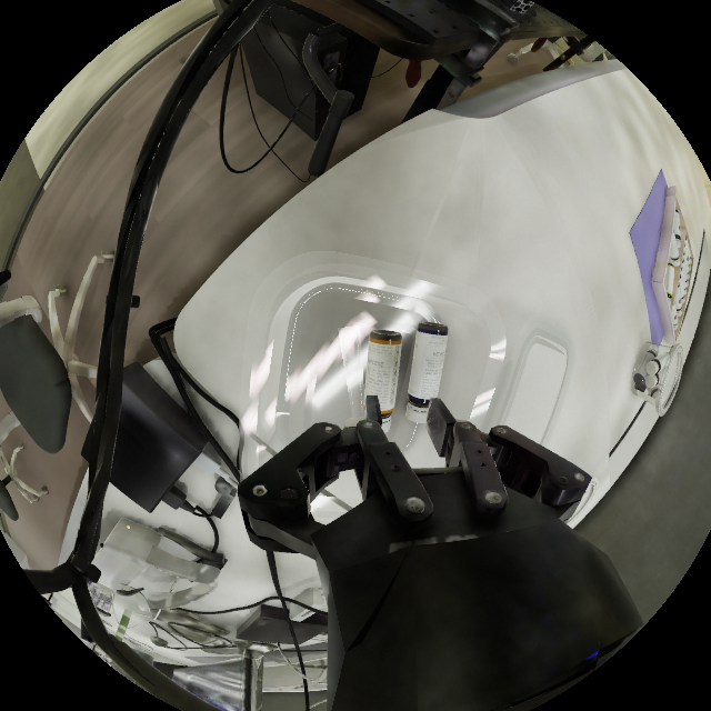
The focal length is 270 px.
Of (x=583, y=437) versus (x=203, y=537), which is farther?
(x=583, y=437)

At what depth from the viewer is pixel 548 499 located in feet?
0.250

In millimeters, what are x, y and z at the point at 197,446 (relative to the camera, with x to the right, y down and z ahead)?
(-126, 72, 184)

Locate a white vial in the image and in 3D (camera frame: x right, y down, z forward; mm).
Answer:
[381,381], at (19, 19, 193)

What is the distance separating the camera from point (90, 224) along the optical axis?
659 mm

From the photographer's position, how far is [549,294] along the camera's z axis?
0.223 metres

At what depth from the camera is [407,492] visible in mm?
74

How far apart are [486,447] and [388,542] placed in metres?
0.059

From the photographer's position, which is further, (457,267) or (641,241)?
(641,241)

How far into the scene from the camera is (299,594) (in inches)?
11.70

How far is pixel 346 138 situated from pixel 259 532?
1072mm

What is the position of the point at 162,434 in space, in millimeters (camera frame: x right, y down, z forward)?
(-152, 63, 172)

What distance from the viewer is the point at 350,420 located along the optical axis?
13.8 centimetres

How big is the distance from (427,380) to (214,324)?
167mm

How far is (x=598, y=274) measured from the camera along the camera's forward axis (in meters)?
0.228

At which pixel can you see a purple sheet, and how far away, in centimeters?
(642, 249), 23.0 centimeters

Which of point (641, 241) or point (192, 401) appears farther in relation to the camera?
point (641, 241)

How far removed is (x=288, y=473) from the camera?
0.279 feet

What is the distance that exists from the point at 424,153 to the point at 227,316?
0.205 meters
